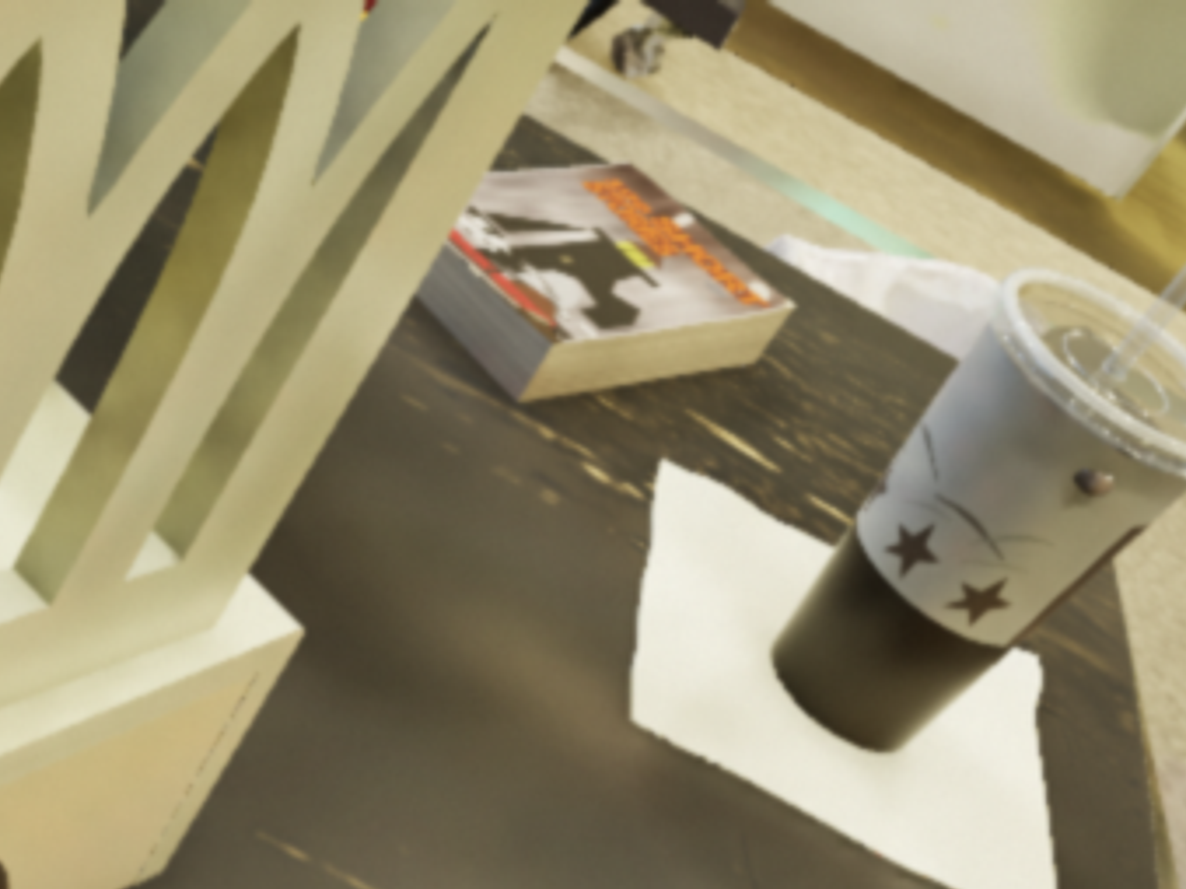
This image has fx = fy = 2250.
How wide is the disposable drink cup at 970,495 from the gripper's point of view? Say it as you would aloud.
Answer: Sixty-nine millimetres.
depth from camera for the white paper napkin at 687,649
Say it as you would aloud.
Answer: Seven hundred seventy-five millimetres.
